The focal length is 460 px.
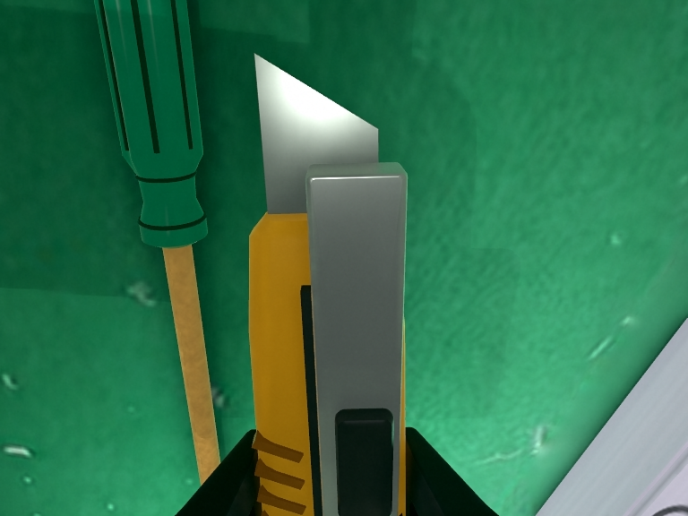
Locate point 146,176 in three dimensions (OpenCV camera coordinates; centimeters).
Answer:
(-4.8, -2.0, 11.2)

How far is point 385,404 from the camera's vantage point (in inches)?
3.09

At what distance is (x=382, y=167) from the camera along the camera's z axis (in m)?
0.068

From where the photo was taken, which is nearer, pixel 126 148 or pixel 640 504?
pixel 126 148

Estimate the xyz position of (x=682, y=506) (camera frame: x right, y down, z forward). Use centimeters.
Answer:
(10.4, 7.6, 14.1)

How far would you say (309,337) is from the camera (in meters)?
0.073

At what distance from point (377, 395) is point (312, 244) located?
0.095 feet

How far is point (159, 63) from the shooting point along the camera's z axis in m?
0.101

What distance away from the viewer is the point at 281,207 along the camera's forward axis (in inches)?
2.93

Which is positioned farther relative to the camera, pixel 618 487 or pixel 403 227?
pixel 618 487

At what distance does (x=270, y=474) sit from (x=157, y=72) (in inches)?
3.43

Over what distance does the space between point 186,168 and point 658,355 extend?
15.9 cm

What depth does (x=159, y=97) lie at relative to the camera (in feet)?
0.341

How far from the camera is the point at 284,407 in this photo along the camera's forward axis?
0.263ft

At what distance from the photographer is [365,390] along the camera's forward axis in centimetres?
7.7

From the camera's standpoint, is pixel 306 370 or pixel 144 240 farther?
pixel 144 240
